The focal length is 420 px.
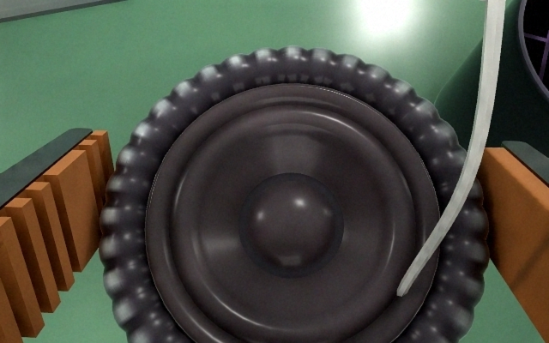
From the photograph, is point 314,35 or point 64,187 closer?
point 64,187

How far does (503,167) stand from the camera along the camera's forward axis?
0.061 metres

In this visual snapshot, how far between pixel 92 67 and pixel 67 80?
1.2 centimetres

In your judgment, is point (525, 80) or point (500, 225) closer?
point (500, 225)

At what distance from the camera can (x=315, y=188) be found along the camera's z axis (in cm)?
7.0

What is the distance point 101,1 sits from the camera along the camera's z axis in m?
0.198

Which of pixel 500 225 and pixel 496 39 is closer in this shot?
pixel 496 39

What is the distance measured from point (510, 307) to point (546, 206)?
135mm

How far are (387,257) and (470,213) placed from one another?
14 mm

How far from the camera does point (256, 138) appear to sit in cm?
6.8

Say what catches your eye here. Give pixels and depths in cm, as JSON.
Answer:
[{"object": "ribbed round cap", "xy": [361, 186], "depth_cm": 6.7}]

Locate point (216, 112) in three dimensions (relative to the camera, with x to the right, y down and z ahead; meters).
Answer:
(-0.009, -0.009, 0.067)

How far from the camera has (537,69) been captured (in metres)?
0.119

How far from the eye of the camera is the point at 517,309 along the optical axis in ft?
0.532

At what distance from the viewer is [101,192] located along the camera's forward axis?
0.067m

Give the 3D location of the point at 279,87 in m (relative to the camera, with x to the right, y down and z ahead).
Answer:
(0.001, -0.013, 0.067)

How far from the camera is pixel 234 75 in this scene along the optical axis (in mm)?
68
